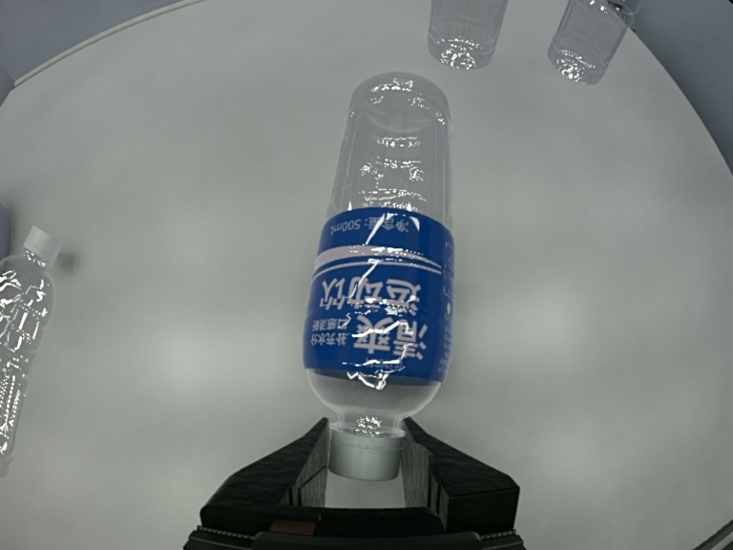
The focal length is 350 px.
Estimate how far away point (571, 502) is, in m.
0.160
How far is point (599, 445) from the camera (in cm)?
17.1
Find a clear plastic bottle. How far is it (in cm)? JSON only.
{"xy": [396, 231], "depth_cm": 13.8}
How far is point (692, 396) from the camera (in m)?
0.175
